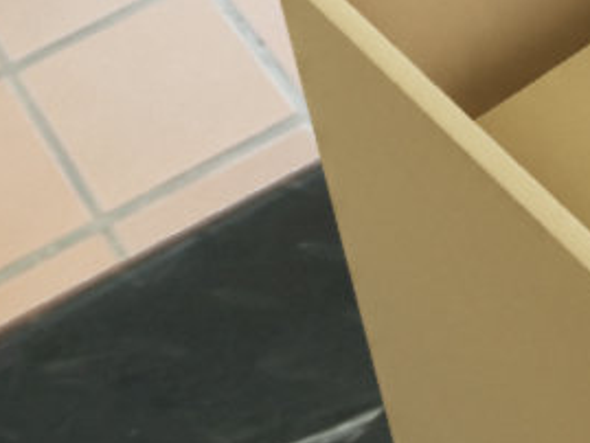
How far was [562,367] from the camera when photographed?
25.7 cm

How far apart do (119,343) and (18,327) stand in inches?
1.43

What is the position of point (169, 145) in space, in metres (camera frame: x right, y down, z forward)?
(-0.147, -0.089, 1.829)

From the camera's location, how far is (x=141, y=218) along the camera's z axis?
69.89 inches

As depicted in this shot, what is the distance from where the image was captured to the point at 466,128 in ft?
0.790

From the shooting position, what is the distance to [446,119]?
9.54 inches

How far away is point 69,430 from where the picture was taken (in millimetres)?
497

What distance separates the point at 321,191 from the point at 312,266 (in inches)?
1.22

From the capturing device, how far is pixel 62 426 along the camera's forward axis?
1.636 ft

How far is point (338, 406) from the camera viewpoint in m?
0.488

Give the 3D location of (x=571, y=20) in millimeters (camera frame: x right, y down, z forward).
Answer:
(58, -42, 323)

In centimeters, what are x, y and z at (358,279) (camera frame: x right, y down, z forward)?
(1.4, 1.3, 33.9)

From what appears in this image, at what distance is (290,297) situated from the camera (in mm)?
514

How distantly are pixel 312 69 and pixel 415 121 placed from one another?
0.120 ft

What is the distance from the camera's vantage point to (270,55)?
1.886 metres

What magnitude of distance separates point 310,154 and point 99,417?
130.5cm
